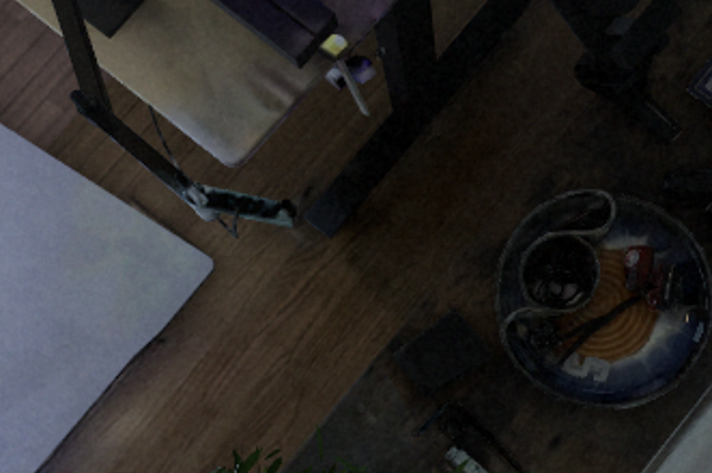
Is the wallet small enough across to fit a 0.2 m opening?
yes
